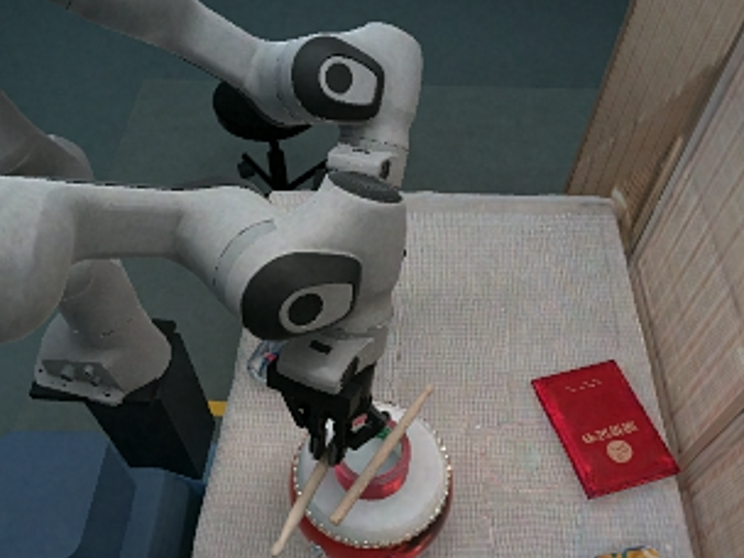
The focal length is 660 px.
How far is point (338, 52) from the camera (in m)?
0.71
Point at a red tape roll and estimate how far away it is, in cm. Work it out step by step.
Pixel: (395, 483)
Endpoints: (373, 501), (411, 448)
Span in the image = sqrt((411 - 373)**2 + (501 - 448)**2) = 65 px
Physical span ~ 8.6 cm
Distance from the camera = focal length * physical span / span in the image = 660 * 8.6 / 65 = 87.3 cm
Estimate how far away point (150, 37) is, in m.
0.67
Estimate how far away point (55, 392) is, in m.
1.09
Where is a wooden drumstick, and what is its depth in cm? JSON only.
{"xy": [302, 507], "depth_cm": 74.9}
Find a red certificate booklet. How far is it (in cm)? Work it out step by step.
Pixel: (608, 453)
Endpoints: (577, 369), (635, 486)
Span in the image = sqrt((635 - 577)**2 + (486 - 369)**2) = 131 px
Physical span ~ 22.1 cm
Distance from the camera = focal length * physical span / span in the image = 660 * 22.1 / 131 = 111.3 cm
